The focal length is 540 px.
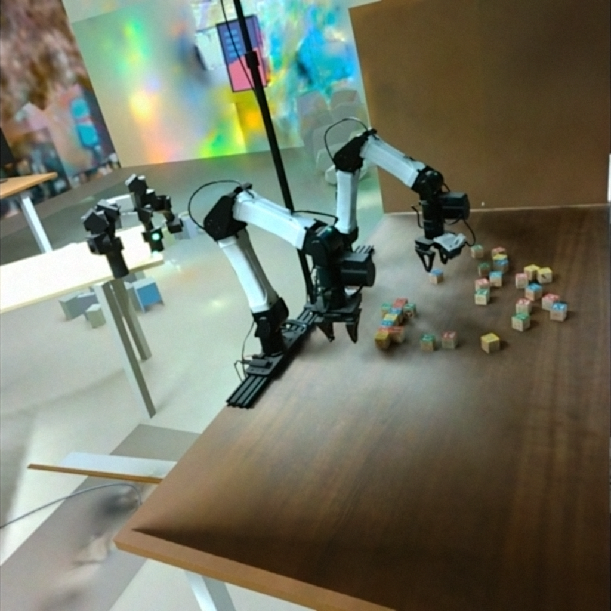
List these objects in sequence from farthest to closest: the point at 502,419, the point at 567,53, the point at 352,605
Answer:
1. the point at 567,53
2. the point at 502,419
3. the point at 352,605

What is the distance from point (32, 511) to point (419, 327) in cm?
175.7

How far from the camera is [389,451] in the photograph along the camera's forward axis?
1.049 metres

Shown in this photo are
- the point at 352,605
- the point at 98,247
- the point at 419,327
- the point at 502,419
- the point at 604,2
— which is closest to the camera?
the point at 352,605

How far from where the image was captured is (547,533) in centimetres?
82.9

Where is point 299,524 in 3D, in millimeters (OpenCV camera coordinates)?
(-10, 378, 939)

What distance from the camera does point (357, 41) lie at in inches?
77.18

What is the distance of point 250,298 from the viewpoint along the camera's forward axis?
1.321 metres

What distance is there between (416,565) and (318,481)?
25.0 centimetres

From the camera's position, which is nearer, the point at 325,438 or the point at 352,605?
the point at 352,605

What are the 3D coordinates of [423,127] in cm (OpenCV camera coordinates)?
(44.1, -66.4, 203.0)

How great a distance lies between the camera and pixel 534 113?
1850 mm

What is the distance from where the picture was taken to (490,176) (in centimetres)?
201.1

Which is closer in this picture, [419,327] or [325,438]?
[325,438]

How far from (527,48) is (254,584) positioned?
1.747 m

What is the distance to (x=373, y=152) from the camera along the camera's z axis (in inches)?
59.52

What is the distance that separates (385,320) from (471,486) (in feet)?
1.869

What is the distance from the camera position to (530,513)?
86.7 centimetres

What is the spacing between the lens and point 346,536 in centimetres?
89.9

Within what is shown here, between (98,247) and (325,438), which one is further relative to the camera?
(98,247)

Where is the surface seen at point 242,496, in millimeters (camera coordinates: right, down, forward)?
(-118, 359, 1023)

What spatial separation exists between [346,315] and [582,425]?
51.0 centimetres

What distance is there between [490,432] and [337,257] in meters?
0.468
